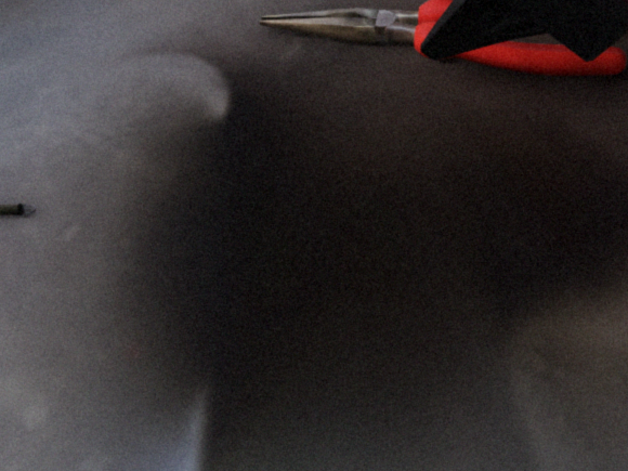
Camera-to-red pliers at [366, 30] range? 42.1 centimeters
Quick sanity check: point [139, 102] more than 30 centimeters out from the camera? yes
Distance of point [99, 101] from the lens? 41.9 centimeters
